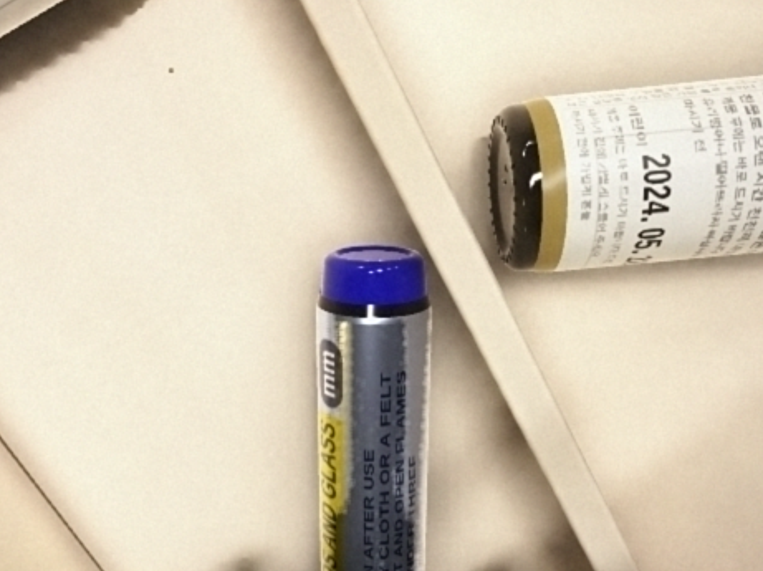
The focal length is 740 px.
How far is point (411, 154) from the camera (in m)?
0.091
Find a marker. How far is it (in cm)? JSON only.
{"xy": [391, 406], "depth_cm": 10.8}
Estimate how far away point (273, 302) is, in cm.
12.2
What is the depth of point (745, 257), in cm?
12.0
